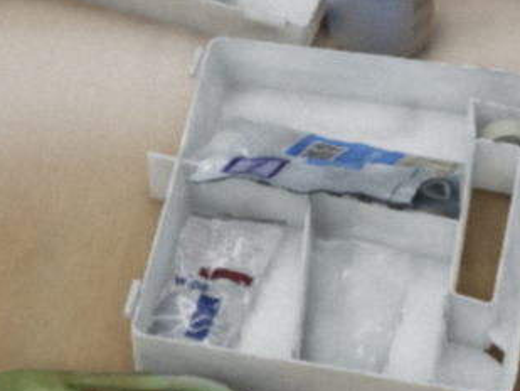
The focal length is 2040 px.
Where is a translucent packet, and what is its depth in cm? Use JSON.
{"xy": [389, 278], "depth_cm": 113.5}
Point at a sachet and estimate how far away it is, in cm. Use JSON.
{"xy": [196, 307], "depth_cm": 111.1}
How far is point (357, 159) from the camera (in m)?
1.181
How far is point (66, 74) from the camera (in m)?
1.246
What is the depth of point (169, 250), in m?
1.133
